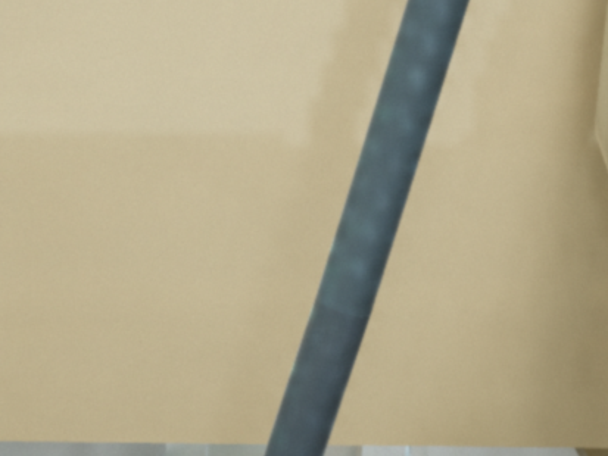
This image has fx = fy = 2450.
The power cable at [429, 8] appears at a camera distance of 0.34 metres.
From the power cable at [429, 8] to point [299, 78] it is 0.08 metres.
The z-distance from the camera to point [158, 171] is 0.42 metres.
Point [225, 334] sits 0.43 metres from the camera.
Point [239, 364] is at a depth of 0.43 metres.
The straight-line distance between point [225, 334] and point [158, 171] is 0.03 metres.
